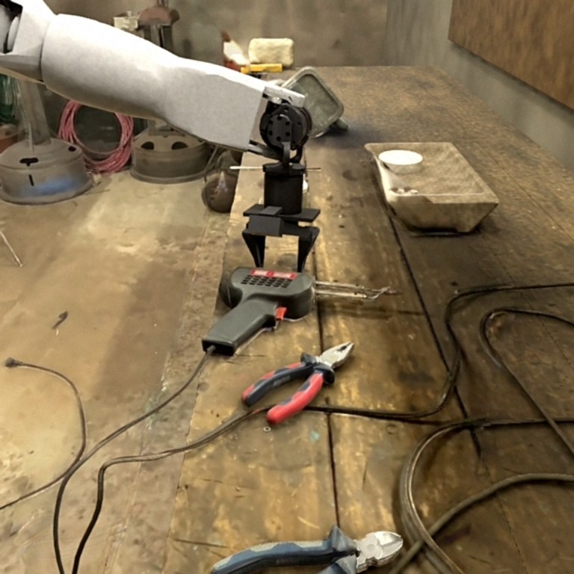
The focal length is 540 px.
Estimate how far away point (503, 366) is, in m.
0.670
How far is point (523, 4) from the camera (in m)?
1.480
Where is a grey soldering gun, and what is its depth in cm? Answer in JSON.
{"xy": [251, 311], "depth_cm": 72.6}
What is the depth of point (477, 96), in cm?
190.0
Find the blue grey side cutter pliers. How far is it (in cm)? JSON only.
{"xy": [306, 555], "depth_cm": 44.6}
